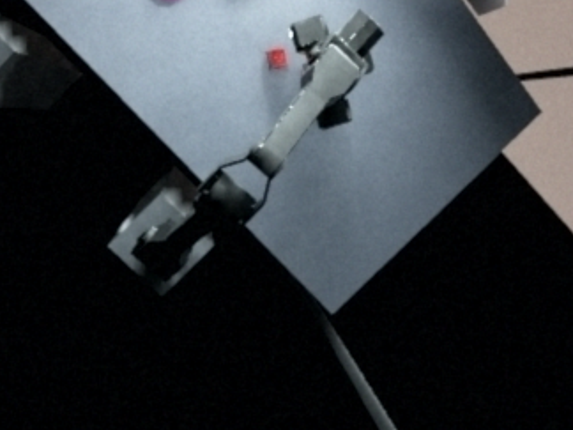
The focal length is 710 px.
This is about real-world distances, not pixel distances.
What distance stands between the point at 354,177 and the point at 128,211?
919 millimetres

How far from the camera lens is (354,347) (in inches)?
86.58

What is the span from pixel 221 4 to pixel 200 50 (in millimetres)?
90

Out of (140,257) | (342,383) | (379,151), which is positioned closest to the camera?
(140,257)

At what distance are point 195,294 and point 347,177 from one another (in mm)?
909

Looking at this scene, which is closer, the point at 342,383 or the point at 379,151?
the point at 379,151

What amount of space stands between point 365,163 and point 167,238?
427mm

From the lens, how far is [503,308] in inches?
88.17

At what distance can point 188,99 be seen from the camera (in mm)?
1298

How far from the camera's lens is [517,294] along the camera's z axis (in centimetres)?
223.8

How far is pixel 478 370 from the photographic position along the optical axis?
7.414 ft

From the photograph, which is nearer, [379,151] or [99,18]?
[99,18]

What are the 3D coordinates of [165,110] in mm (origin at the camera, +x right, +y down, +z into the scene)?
(-223, -191, 1296)

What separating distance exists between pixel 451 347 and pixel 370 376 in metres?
0.27

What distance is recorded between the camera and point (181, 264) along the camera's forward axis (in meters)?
1.19

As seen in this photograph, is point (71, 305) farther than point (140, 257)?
Yes

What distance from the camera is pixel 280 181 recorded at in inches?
52.76

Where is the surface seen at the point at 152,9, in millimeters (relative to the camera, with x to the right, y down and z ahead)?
(-240, -367, 1269)

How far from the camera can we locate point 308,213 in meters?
1.35

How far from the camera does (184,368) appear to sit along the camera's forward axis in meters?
2.14

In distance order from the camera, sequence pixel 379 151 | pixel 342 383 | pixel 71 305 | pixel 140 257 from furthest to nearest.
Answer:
pixel 342 383 > pixel 71 305 > pixel 379 151 > pixel 140 257

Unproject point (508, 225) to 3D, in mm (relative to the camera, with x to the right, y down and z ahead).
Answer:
(682, 34, 2202)

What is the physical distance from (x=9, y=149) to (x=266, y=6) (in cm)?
104.4
